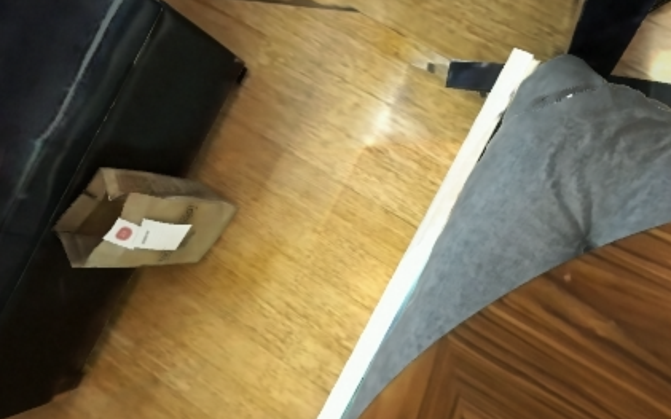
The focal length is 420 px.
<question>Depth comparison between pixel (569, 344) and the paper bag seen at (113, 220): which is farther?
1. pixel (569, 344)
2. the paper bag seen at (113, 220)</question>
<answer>2</answer>
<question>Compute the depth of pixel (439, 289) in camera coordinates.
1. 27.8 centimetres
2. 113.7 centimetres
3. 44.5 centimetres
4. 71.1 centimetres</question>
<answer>4</answer>
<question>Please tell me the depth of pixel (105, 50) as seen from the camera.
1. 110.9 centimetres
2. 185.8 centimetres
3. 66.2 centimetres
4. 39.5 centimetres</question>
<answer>1</answer>
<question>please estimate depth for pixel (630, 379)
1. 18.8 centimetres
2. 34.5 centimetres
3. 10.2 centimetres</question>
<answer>1</answer>
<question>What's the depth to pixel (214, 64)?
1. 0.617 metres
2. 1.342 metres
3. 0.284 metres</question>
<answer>2</answer>
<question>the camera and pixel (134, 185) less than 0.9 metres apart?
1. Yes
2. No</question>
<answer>2</answer>
